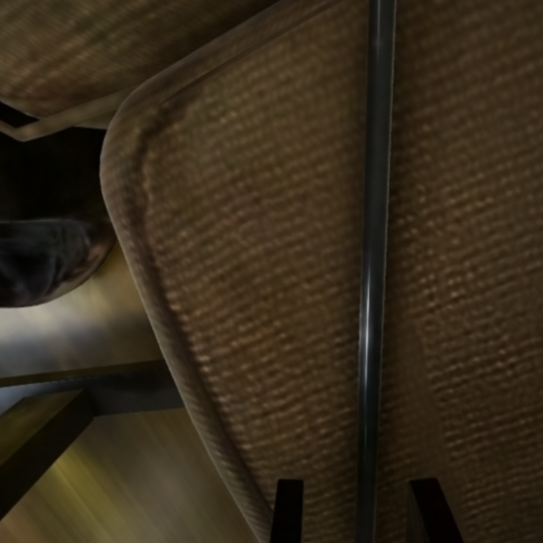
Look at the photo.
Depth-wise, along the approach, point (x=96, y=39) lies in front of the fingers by 3.5 cm.
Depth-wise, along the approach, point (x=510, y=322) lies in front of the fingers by 1.2 cm.
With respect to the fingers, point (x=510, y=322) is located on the right.
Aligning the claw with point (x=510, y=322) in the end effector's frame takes 4.3 cm to the right and 4.9 cm up.
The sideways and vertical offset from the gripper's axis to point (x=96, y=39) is 7.5 cm to the left and 12.8 cm up.
